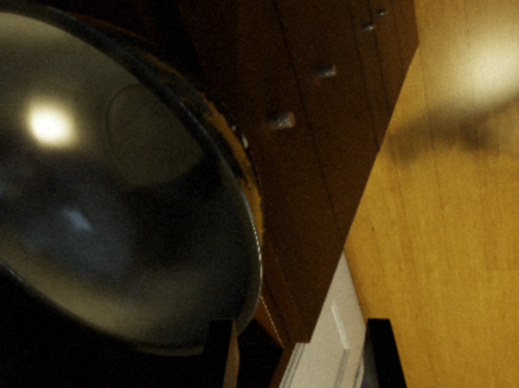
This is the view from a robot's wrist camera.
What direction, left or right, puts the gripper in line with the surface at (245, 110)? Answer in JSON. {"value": "left"}
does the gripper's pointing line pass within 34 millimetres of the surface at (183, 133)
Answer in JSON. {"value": false}
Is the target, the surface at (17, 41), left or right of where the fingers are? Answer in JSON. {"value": "left"}
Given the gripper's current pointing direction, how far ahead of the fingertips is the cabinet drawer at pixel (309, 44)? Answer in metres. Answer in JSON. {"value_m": 0.309}
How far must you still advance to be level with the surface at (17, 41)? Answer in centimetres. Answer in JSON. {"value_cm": 12.0}
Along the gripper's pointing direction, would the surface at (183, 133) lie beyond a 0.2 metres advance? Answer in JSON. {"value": false}
